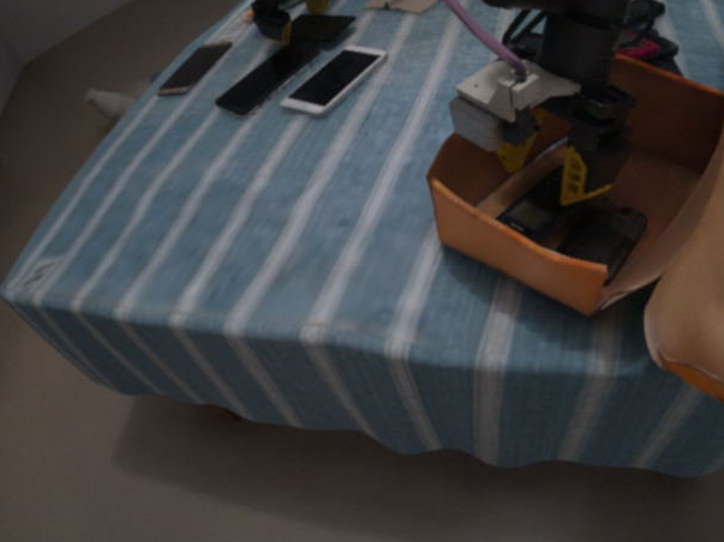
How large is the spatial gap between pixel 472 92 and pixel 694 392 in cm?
27.6

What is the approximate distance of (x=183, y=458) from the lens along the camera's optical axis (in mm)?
953

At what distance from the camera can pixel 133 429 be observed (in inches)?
40.24

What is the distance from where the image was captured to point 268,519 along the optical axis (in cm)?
84.0

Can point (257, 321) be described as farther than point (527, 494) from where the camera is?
No

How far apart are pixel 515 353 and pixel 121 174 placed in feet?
1.905

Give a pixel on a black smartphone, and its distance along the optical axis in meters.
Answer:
(246, 89), 0.735 meters

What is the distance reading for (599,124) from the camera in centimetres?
35.0

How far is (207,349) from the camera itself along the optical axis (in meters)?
0.535

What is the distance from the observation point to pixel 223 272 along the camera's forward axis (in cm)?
53.5

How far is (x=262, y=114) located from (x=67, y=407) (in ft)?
2.770

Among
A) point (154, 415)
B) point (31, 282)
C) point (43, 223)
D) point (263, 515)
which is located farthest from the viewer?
point (154, 415)

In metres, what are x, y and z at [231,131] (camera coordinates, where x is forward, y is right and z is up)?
(0.697, -0.174, 0.182)

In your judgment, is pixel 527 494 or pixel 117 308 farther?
pixel 527 494

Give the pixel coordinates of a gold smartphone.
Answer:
[203,64]

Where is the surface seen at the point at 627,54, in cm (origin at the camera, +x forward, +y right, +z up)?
(48.3, 26.5, 22.1)

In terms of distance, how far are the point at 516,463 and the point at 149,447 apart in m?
0.739

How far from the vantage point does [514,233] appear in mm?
353

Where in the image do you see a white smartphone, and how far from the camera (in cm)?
(359, 61), 71.0 cm

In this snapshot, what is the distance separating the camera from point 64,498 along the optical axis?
0.964 m
